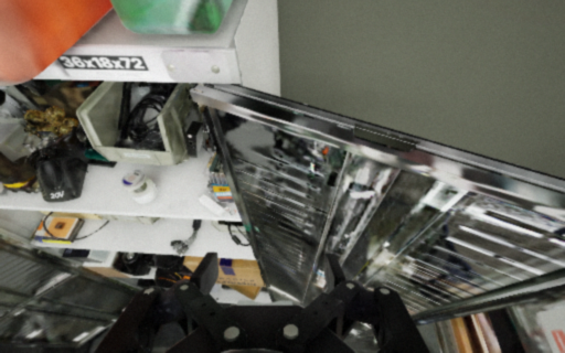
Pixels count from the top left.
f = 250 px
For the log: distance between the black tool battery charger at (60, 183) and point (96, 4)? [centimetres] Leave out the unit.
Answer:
57.4
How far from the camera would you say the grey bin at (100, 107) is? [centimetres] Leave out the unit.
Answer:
61.1
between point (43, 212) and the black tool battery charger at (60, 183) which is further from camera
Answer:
point (43, 212)
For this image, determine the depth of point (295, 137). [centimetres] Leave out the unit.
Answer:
25.1
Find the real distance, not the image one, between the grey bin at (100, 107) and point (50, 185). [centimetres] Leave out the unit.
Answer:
23.8
